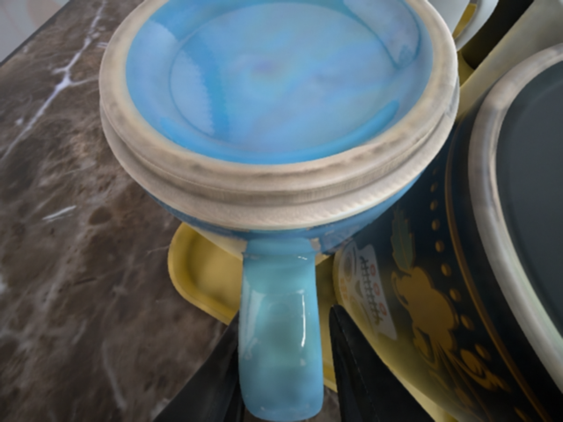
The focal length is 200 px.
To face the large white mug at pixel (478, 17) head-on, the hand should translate 11.7 centimetres to the right and 14.4 centimetres up.
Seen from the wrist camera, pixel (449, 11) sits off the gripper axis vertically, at 12.9 centimetres up.
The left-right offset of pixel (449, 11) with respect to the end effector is 6.8 centimetres to the right.
